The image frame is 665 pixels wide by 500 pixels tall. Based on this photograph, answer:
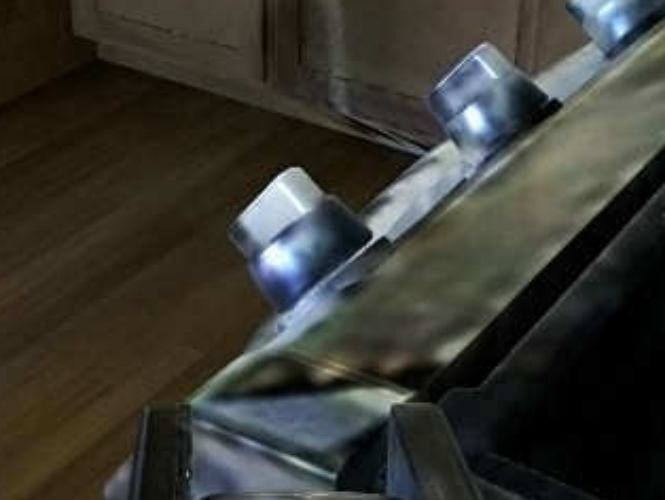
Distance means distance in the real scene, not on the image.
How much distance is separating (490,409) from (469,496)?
213 mm

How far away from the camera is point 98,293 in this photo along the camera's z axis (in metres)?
2.056

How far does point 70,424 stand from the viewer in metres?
1.778

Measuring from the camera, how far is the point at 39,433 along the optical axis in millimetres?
1761

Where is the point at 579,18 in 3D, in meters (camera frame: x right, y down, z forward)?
(0.123, -0.116, 0.652)

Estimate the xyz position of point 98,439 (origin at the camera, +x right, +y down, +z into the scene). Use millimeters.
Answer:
(-319, 258, 1754)

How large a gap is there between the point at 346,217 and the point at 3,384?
59.64 inches

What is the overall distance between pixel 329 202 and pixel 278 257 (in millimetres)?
26

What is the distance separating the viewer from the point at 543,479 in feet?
1.077

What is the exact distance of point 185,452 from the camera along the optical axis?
144 millimetres

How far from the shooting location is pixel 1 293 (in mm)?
2048

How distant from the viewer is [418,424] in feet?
0.512

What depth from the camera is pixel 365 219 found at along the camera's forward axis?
61.9cm

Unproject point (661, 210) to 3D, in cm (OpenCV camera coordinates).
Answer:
(10.8, -1.3, 43.5)

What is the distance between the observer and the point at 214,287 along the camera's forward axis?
2080 mm

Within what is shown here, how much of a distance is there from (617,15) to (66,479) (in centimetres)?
123.4
